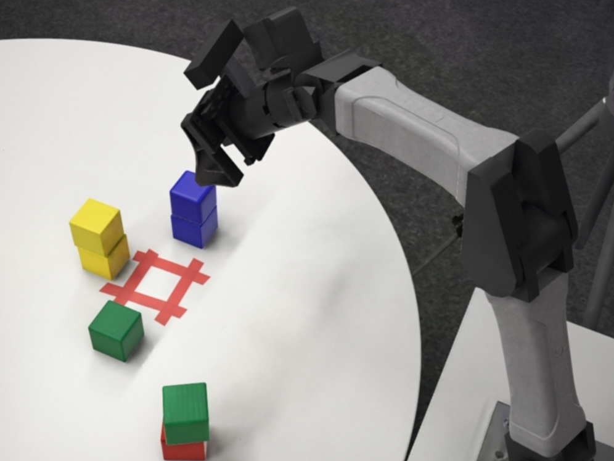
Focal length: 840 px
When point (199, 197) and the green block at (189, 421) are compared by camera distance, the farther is point (199, 197).
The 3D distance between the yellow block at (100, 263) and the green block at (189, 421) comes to 316 millimeters.
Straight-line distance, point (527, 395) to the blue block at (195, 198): 527 millimeters.
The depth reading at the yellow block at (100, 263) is 1146 millimeters.
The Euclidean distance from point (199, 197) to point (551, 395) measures 547 millimeters.
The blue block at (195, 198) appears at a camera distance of 1144 millimeters.
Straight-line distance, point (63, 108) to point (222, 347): 547 millimeters.
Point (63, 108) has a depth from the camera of 1399 millimeters.
